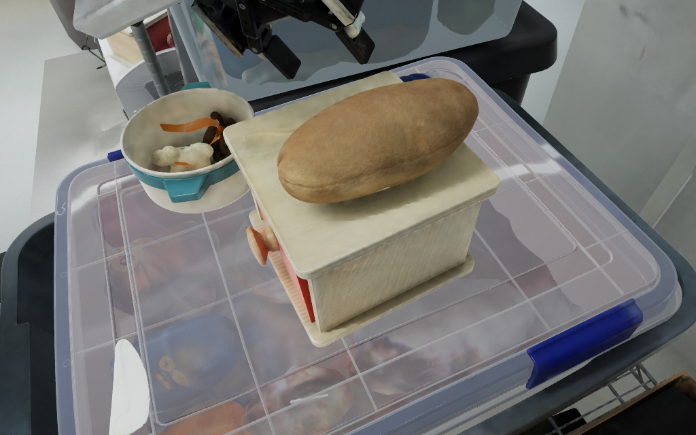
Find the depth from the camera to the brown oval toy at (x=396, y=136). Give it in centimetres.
28
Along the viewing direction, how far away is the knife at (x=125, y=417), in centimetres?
34
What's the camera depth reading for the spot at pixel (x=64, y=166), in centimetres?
200
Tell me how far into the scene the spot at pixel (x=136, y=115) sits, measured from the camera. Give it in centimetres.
46
